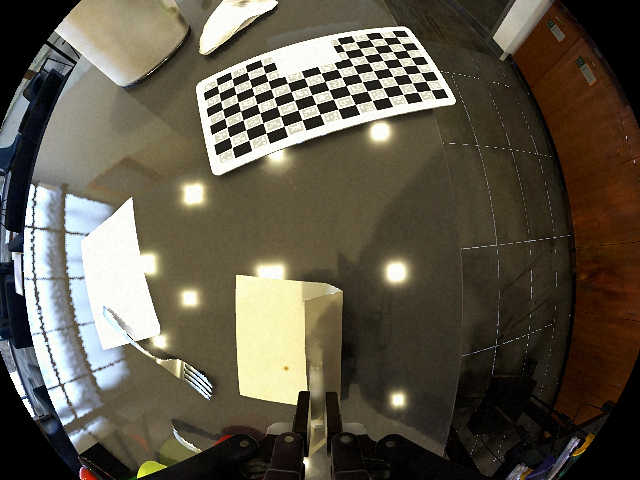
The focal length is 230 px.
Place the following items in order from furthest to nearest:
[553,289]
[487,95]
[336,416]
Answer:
1. [487,95]
2. [553,289]
3. [336,416]

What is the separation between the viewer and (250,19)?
22.5cm

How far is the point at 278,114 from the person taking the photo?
0.203 metres

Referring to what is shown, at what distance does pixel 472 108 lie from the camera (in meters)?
1.130

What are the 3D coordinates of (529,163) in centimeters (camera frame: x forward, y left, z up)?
(107.4, -142.8, 52.1)

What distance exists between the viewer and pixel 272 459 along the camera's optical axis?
0.060 metres

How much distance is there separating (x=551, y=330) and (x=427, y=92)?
6.137 ft

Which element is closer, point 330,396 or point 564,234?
point 330,396

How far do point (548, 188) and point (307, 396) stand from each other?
75.64 inches

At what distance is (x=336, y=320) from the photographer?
0.151 m

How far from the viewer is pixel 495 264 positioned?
1.048m

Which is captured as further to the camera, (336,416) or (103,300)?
(103,300)

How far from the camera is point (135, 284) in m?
0.212

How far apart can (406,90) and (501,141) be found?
4.904ft

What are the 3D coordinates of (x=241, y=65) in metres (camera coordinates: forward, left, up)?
(0.202, 0.089, 0.198)

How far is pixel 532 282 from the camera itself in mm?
1015

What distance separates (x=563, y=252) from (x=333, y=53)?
191.6 cm
